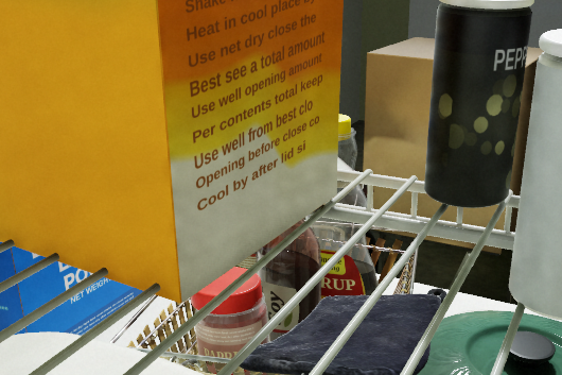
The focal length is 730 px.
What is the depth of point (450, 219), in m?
2.254
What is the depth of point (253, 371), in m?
0.588
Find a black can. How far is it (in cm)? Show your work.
Position in the image: (461, 114)
Edges: (430, 94), (520, 101)
Size in the image = sqrt((520 - 430)^2 + (101 - 94)^2) = 90 px
Real size: about 4.0 cm
Depth = focal length * real size / size in the image = 730 * 4.0 / 90 = 32.4 cm
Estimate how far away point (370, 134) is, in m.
2.252
